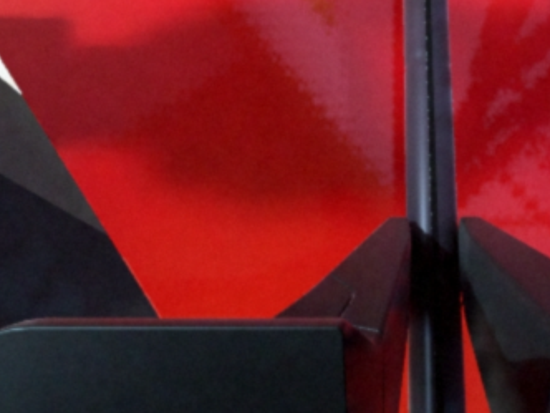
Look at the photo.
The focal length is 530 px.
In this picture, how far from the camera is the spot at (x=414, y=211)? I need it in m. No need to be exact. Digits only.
0.11
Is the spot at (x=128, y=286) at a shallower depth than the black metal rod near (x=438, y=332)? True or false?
false
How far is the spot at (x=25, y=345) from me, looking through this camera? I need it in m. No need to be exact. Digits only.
0.04
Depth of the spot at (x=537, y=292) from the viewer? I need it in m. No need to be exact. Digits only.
0.06
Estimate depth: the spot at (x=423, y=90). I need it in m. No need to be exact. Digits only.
0.11
